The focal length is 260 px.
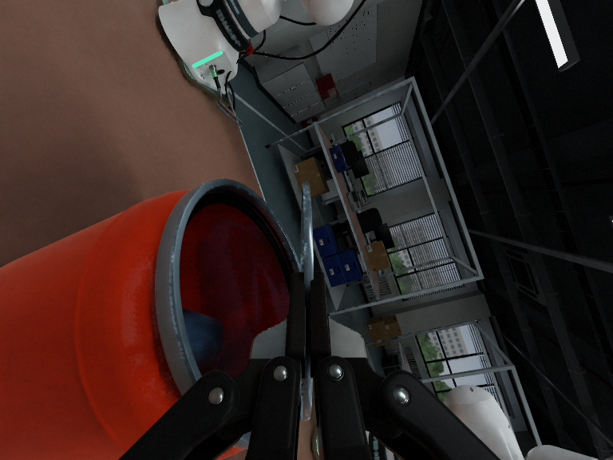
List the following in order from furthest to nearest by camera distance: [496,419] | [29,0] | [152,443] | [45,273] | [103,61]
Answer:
[496,419] → [103,61] → [29,0] → [45,273] → [152,443]

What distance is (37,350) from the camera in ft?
0.38

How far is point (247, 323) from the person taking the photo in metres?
0.27

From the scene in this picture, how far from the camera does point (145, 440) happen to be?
6.6 cm

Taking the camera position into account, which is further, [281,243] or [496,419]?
[496,419]

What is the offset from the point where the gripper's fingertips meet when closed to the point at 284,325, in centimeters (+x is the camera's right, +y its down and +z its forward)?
(-0.9, 1.0, -2.5)

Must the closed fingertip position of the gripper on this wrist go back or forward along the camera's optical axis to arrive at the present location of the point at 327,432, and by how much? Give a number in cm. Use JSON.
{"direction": "back", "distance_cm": 5.4}

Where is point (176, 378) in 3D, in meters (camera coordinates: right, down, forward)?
(-0.051, 0.059, 0.101)

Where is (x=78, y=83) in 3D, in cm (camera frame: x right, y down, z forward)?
(-29.5, -18.9, 33.2)

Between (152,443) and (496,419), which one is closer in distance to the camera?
(152,443)

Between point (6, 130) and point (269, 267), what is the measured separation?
0.28m

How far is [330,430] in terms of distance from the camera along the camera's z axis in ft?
0.22

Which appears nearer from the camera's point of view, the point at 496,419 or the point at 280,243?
the point at 280,243

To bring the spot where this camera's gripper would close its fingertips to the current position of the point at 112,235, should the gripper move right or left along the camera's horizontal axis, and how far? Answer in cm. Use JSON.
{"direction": "left", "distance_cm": 9.9}

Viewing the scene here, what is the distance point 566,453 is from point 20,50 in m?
0.88

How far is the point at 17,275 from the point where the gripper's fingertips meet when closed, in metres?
0.17

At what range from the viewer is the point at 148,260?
0.385 ft

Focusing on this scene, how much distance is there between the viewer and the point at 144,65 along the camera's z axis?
1.525 ft

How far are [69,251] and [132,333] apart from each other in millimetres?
73

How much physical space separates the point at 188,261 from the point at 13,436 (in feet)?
0.56

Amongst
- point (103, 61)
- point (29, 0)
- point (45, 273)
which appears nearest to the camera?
point (45, 273)

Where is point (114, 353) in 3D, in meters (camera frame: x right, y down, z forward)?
(-0.078, 0.050, 0.105)

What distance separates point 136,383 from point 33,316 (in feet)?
0.22

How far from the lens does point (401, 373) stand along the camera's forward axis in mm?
78

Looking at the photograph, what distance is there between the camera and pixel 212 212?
0.762 ft

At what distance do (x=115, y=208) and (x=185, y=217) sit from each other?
0.27 m

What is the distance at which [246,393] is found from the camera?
0.08 m
